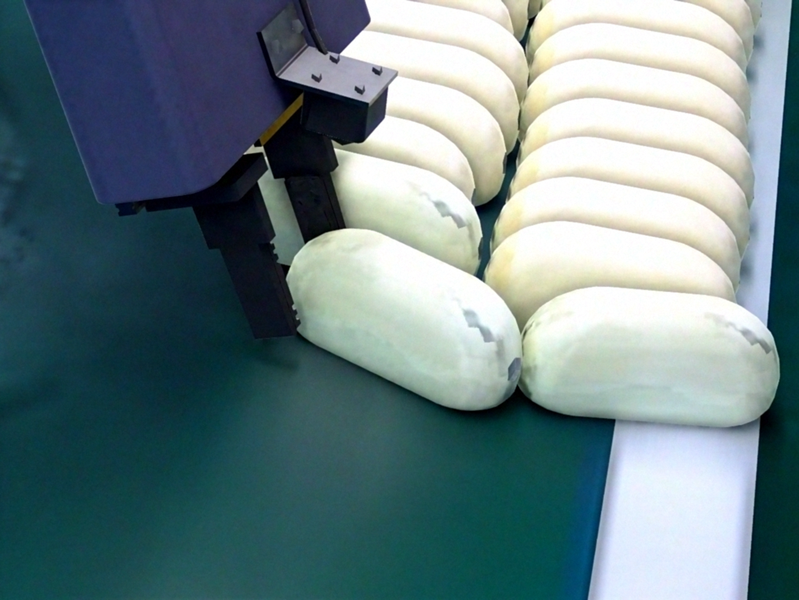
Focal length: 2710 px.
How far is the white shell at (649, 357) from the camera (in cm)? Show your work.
True span: about 4.7 cm
Edges: (645, 421), (655, 290)
Apparent span = sqrt((655 - 645)^2 + (421 - 290)^2) = 131 px
Depth = focal length * true span / apparent span = 2710 * 4.7 / 131 = 97.2 cm
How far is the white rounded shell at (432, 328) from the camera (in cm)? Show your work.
True span: about 9.1 cm
Edges: (292, 261), (520, 371)
Apparent span = sqrt((520 - 292)^2 + (371 - 261)^2) = 253 px
Depth = focal length * true span / apparent span = 2710 * 9.1 / 253 = 97.5 cm
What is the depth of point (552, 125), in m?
1.068
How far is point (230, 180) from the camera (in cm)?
91.1
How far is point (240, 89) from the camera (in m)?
0.907
